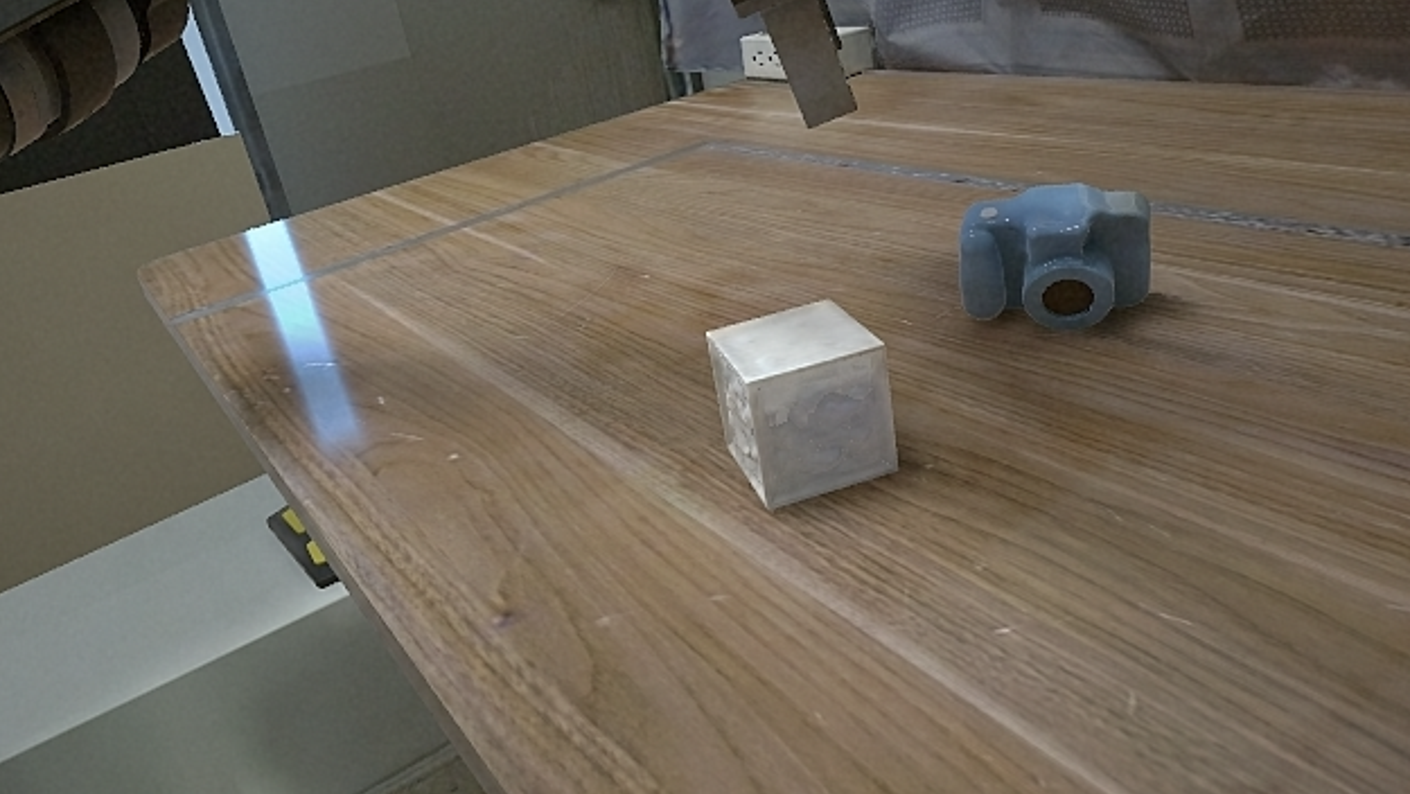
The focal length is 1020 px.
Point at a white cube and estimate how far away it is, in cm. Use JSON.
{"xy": [765, 375], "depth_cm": 35.2}
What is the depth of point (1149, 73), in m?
0.857
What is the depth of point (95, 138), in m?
1.835
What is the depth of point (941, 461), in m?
0.380
